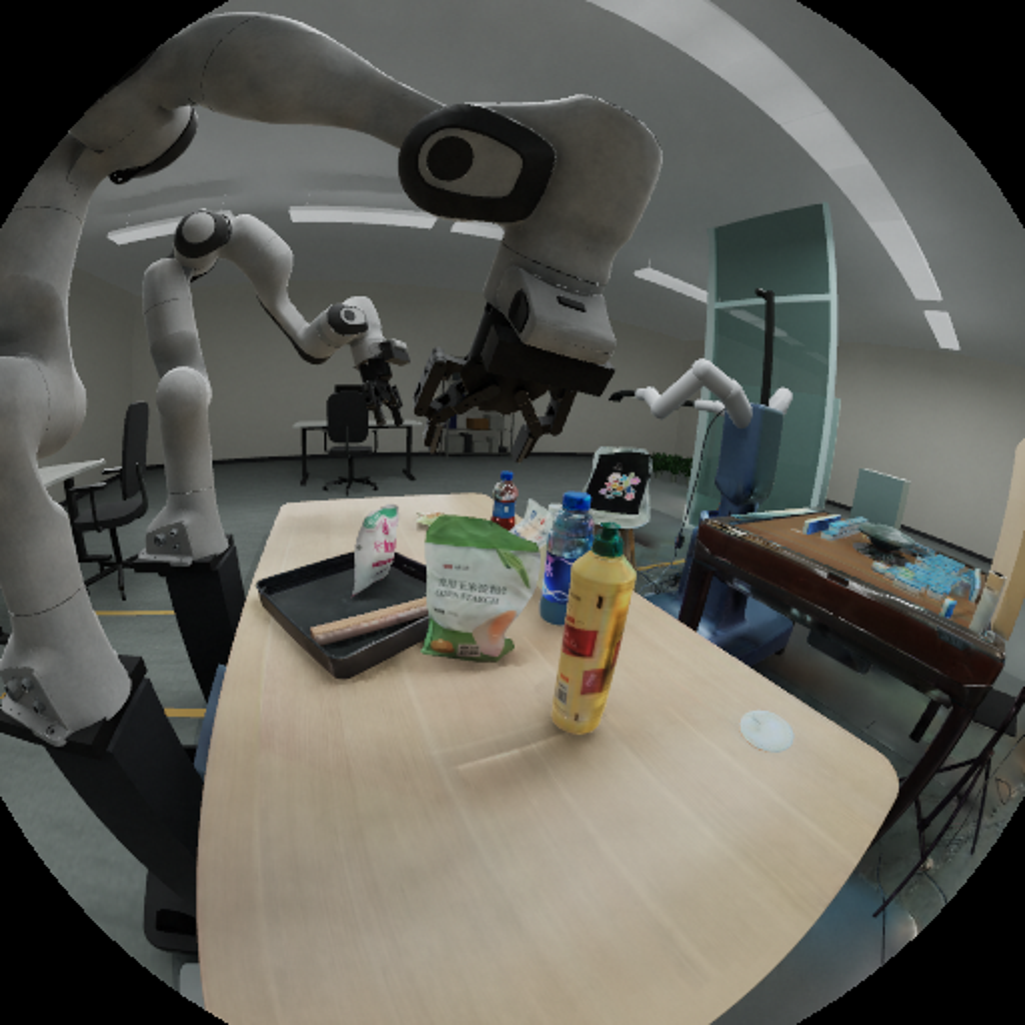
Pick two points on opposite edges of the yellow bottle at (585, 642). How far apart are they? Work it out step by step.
Real size ≈ 5.6 cm
Edges: (562, 639), (620, 647)
Apparent size = √((620 − 562)² + (647 − 639)²) = 59 px
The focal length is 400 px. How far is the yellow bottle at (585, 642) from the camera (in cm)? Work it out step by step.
Distance = focal length × real size / apparent size = 400 × 5.6 / 59 = 38.0 cm
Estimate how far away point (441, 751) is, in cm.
35.3
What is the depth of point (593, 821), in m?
0.28
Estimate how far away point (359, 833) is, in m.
0.24
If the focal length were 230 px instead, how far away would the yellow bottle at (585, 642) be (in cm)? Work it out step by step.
Distance = focal length × real size / apparent size = 230 × 5.6 / 59 = 21.8 cm
